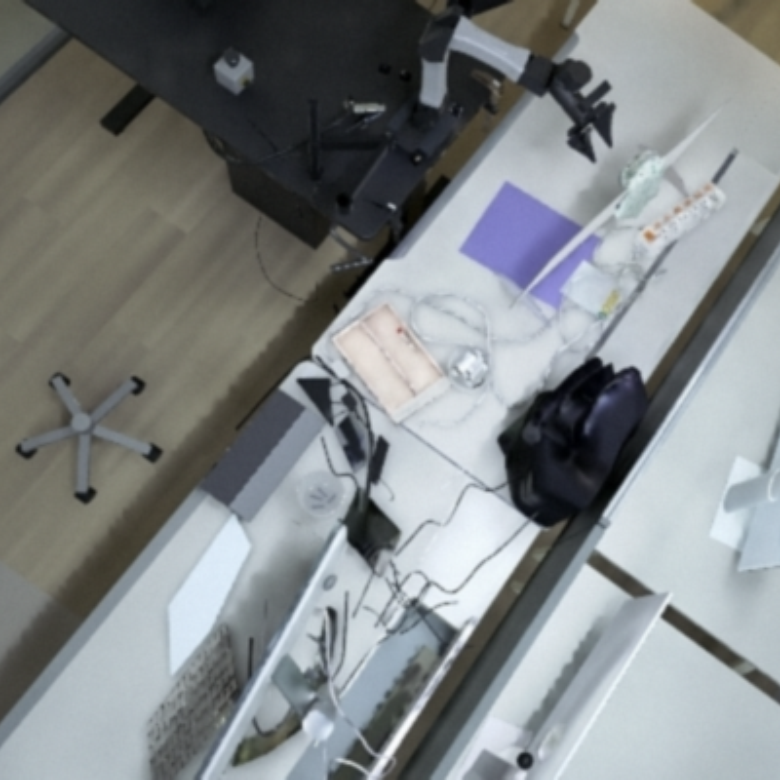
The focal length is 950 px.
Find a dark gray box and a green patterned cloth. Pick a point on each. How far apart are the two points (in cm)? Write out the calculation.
Dark gray box: pixel (246, 490), depth ≈ 226.7 cm
Green patterned cloth: pixel (644, 188), depth ≈ 230.9 cm
Gap in the image plane ≈ 120.7 cm
Depth gap = 230.9 - 226.7 = 4.2 cm
Straight-line distance = sqrt(gap in the image plane^2 + depth gap^2) = sqrt(120.7^2 + 4.2^2) = 120.8 cm
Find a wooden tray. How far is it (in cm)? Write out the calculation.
Position in the image: (398, 375)
Edge pixels: (358, 319), (424, 406)
Apparent span = sqrt((424 - 358)^2 + (406 - 319)^2) = 109 px
Physical span ≈ 28.8 cm
Distance from the camera = focal length * physical span / apparent span = 950 * 28.8 / 109 = 251.0 cm
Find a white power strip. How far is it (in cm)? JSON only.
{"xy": [667, 225], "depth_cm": 265.4}
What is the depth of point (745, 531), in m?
2.50
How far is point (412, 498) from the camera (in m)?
2.38
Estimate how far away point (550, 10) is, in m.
3.69
